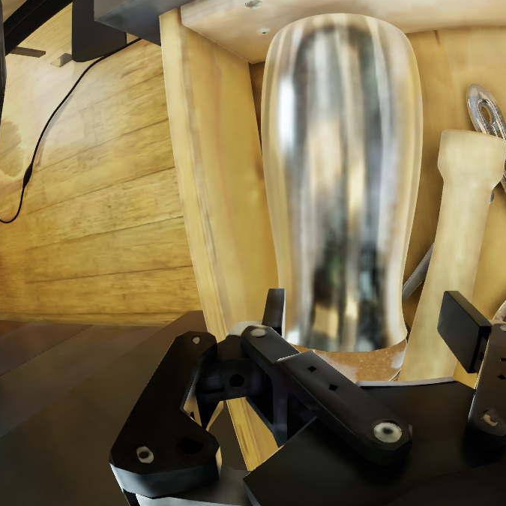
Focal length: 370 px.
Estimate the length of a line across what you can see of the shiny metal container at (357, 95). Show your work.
Real span ≈ 7.3 cm
Opposite edges: (265, 182), (419, 182)
Span in pixels = 419 − 265 = 154 px
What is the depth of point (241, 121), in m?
0.217
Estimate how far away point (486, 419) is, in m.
0.070
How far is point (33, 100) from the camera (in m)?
1.034
